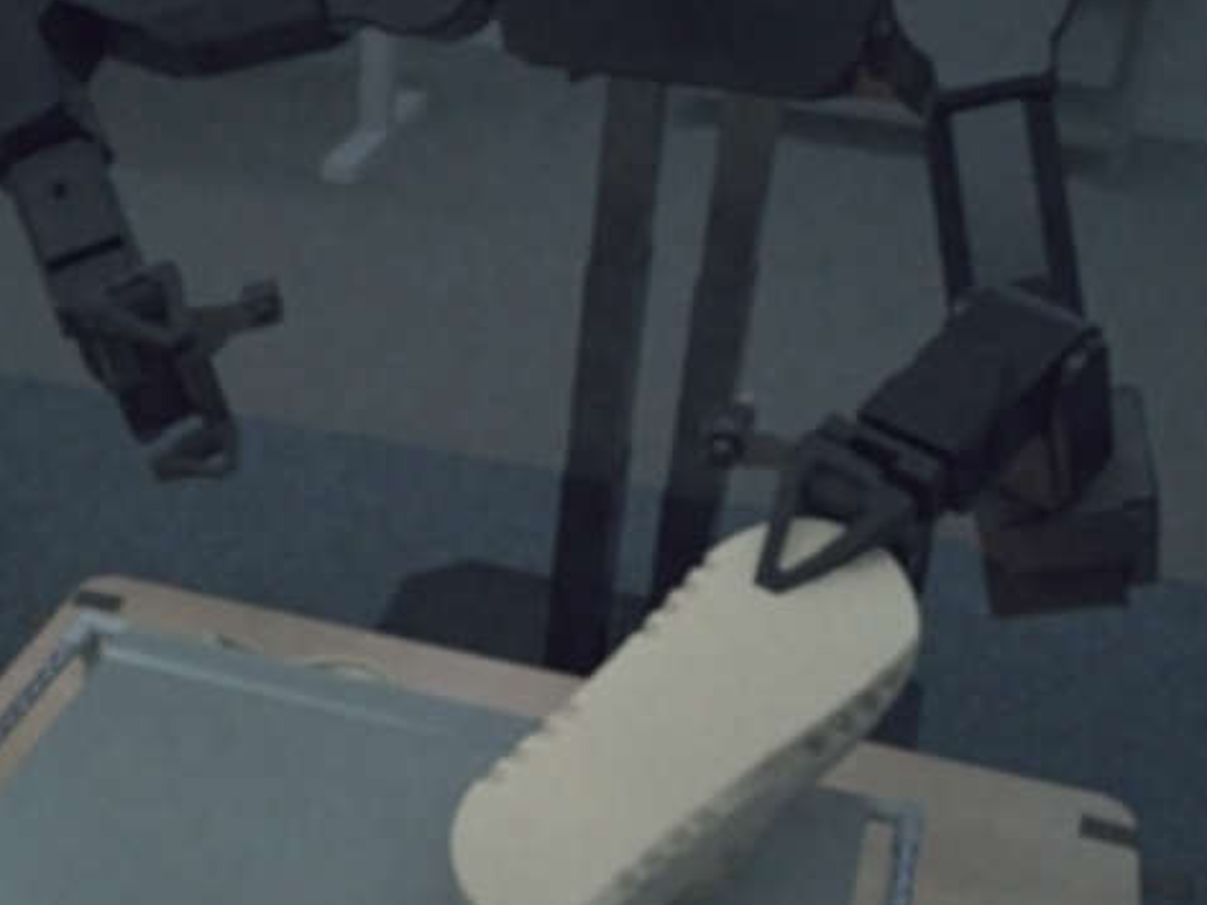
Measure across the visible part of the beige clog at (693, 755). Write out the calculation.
Physical size ~ 10.0 cm
Endpoints: (606, 664), (761, 825)
Size in pixels = sqrt((761 - 606)**2 + (825 - 664)**2) = 223 px
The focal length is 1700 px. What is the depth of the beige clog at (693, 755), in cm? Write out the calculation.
Depth = focal length * physical size / size in pixels = 1700 * 10.0 / 223 = 76.2 cm
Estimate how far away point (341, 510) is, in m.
2.612
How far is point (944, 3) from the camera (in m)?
1.128
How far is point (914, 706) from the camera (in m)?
1.854
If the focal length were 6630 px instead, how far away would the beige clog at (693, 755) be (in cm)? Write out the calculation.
Depth = focal length * physical size / size in pixels = 6630 * 10.0 / 223 = 297.3 cm
